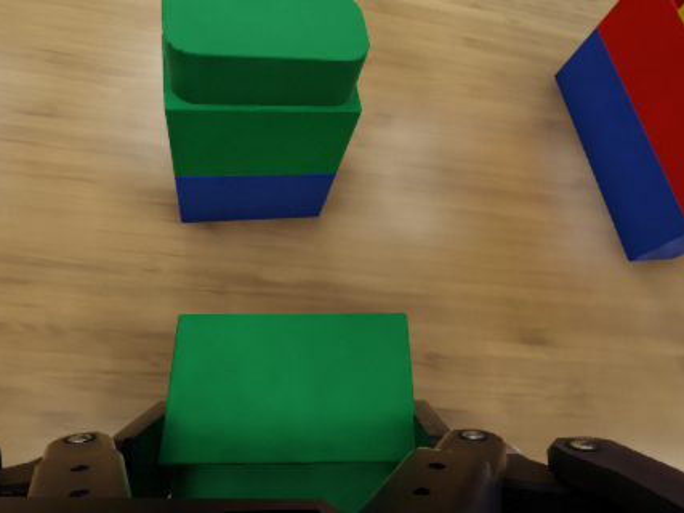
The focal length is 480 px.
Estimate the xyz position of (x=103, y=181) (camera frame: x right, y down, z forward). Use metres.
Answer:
(-0.106, -0.033, 0.210)

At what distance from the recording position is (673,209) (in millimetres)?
236

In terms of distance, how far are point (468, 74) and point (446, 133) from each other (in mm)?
50

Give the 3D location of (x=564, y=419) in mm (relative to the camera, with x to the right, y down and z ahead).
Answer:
(99, 72, 217)

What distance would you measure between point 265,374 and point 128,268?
0.10 m

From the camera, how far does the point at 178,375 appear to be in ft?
0.41

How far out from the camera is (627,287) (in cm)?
25.5

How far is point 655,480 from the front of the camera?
2.87 inches

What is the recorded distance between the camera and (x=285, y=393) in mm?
122

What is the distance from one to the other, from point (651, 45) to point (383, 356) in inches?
8.81

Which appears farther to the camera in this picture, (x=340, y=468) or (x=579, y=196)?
(x=579, y=196)

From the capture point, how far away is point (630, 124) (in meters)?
0.26

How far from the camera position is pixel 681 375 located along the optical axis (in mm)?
241

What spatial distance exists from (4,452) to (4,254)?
7.6 cm

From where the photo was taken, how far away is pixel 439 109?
27.4 cm

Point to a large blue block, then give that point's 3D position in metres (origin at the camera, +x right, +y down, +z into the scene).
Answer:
[593, 113], at (0.143, -0.082, 0.279)

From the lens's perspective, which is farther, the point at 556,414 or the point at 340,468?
the point at 556,414

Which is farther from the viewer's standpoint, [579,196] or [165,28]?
[579,196]
